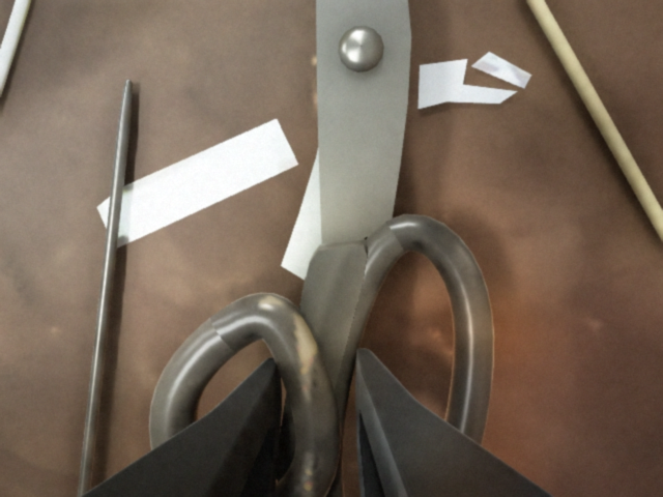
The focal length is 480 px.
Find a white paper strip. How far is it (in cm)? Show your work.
Pixel: (214, 175)
Edge pixels: (186, 158), (208, 205)
Size in the image = √((208 − 186)² + (205 − 158)²) = 52 px
True size ≈ 1.6 cm
Distance from the camera = focal length × true size / size in the image = 480 × 1.6 / 52 = 14.8 cm
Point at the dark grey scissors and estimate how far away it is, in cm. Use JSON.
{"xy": [364, 141], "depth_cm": 11.0}
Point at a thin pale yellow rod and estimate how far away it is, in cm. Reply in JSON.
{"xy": [547, 18], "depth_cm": 14.1}
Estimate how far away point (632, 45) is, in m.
0.15
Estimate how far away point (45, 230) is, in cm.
14.8
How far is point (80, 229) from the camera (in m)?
0.15
